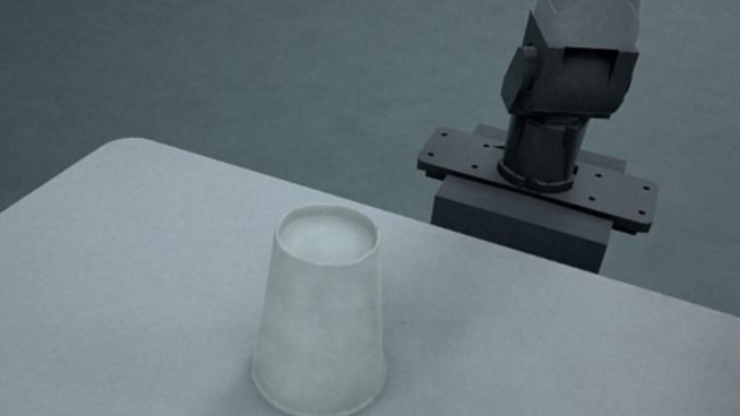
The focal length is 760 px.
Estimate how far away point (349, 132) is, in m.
2.131
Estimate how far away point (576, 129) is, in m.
0.602
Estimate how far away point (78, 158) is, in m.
1.934
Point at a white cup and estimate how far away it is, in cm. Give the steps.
Pixel: (319, 253)
Endpoints: (262, 312), (381, 312)
Size in pixels = 381 - 262 = 119 px
Actual size: about 6.2 cm
Depth = focal length * actual size / size in pixels = 760 * 6.2 / 119 = 39.6 cm
